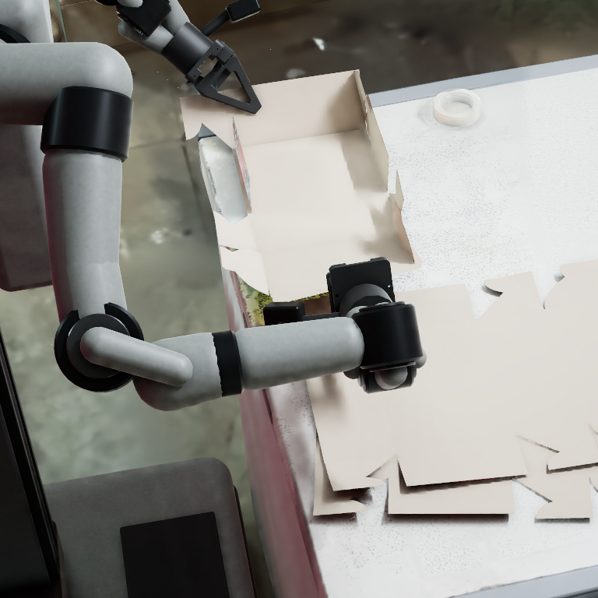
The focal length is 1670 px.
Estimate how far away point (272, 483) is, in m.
2.224
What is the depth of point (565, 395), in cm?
184.3
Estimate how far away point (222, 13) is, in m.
2.180
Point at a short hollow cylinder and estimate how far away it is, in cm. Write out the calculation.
Position in the image: (457, 114)
Edge pixels: (432, 107), (481, 107)
Size in pixels = 481 − 432 = 49 px
Physical size ≈ 6.2 cm
Distance from the camera = focal length × physical size ÷ size in pixels = 1670 × 6.2 ÷ 49 = 211.3 cm
